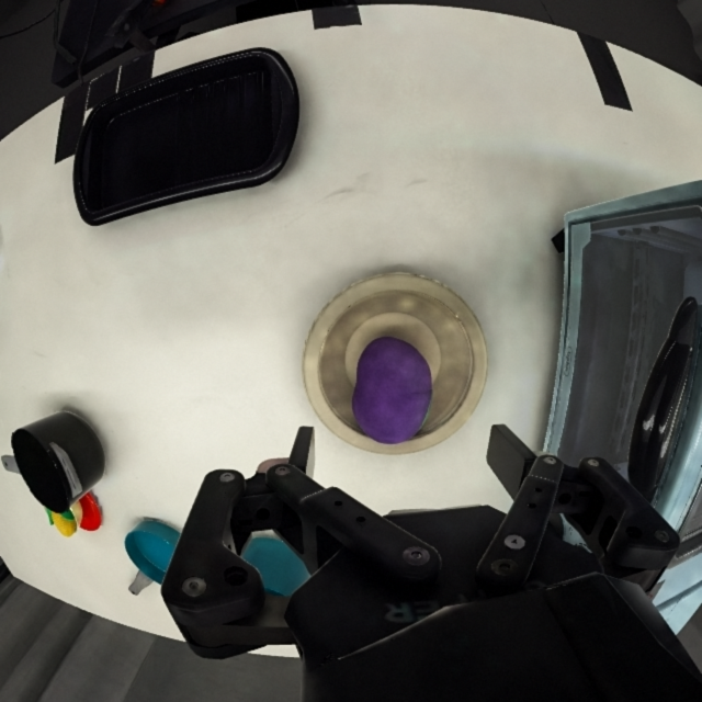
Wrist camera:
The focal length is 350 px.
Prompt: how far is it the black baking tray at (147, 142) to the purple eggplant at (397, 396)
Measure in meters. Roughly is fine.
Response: Straight line: 0.36 m.

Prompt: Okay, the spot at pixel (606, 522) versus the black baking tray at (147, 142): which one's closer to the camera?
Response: Going with the spot at pixel (606, 522).

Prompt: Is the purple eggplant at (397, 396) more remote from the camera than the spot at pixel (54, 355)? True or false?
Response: False

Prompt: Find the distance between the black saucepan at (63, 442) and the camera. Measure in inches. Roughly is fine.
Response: Looks like 11 in.

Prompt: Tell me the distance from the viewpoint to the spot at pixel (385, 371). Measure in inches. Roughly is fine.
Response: The spot at pixel (385, 371) sits about 10 in away.

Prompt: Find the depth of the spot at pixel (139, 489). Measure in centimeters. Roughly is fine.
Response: The camera is 36 cm from the spot at pixel (139, 489).

